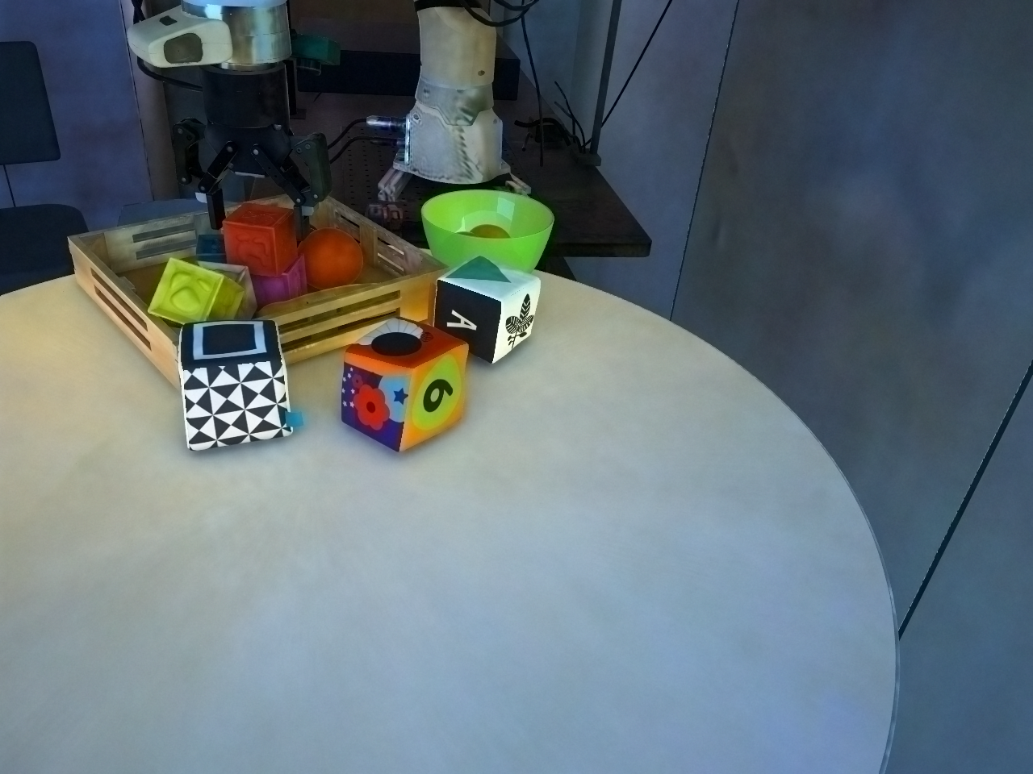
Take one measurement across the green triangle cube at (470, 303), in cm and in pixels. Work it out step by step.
True span ≈ 11.5 cm
Edges: (429, 288), (531, 326)
Span in pixels = √((531 − 429)² + (326 − 288)²) = 109 px
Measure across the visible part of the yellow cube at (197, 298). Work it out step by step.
True span ≈ 7.3 cm
Edges: (159, 283), (235, 313)
Span in pixels = √((235 − 159)² + (313 − 283)²) = 82 px
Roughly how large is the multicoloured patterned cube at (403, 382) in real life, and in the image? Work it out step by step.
True span ≈ 11.7 cm
Edges: (397, 452), (409, 319)
Span in pixels = √((409 − 397)² + (452 − 319)²) = 134 px
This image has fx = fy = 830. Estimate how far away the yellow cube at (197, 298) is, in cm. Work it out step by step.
Depth = focal length × true span / span in pixels = 830 × 7.3 / 82 = 73.9 cm
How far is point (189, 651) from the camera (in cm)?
51.8
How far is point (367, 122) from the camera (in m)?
1.329
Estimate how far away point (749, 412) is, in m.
0.796
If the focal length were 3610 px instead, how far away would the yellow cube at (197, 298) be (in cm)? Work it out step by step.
Depth = focal length × true span / span in pixels = 3610 × 7.3 / 82 = 321.4 cm
